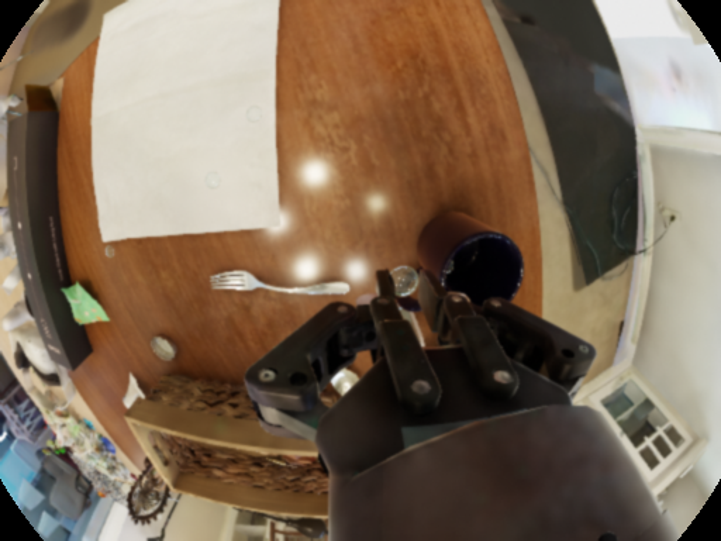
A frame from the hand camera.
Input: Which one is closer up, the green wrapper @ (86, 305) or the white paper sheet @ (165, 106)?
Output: The white paper sheet
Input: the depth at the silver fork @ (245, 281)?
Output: About 323 mm
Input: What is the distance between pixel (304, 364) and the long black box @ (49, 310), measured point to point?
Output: About 509 mm
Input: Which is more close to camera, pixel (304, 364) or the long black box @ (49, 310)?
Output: Pixel (304, 364)
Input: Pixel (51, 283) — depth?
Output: About 264 mm
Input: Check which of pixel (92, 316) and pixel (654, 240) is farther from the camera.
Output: Pixel (654, 240)
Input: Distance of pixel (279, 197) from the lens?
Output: About 292 mm
